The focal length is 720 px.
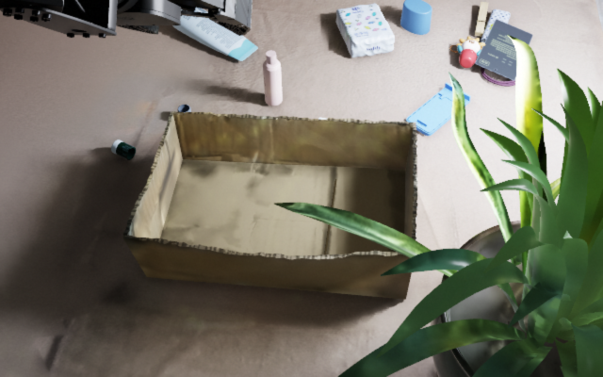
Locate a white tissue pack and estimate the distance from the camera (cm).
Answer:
(361,26), 91.5 cm

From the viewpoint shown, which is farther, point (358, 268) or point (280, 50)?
point (280, 50)

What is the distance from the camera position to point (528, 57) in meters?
0.568

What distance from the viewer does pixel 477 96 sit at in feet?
2.848

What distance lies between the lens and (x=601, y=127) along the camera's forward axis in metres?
0.420

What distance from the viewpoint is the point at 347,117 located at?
2.783 ft

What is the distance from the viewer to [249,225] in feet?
2.432

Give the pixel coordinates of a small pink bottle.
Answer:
(274, 71)

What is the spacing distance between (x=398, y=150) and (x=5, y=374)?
0.438 meters

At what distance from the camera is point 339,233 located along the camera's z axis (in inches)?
28.87

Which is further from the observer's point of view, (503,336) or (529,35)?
(529,35)

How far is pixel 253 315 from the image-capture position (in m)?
0.678

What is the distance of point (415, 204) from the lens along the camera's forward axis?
66.5cm

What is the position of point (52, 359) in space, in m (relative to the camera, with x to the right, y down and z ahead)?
(-0.225, 0.154, 0.652)

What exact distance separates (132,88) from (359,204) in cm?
33.0

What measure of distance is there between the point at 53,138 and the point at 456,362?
54.9 centimetres

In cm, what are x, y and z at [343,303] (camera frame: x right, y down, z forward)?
(4.0, 10.9, 68.5)

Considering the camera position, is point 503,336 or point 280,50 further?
point 280,50

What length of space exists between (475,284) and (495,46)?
596 mm

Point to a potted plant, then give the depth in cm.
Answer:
[545,290], 42.1 cm
